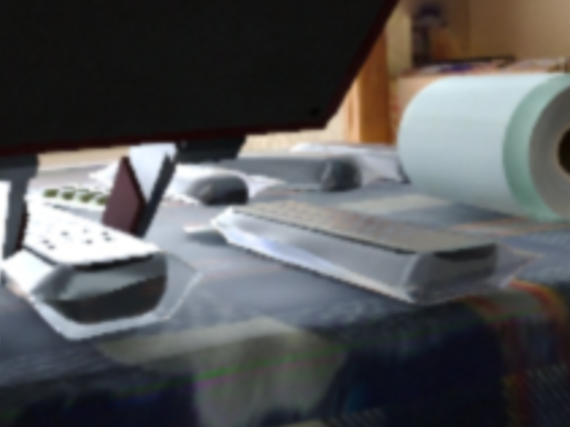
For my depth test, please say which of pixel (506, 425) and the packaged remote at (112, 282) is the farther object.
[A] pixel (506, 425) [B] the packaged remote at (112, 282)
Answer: A
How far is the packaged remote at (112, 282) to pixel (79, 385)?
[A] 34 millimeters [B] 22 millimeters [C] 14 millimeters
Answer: A
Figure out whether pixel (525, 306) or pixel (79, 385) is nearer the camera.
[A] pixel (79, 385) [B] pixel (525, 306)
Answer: A
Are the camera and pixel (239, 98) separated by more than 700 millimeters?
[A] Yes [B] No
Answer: B
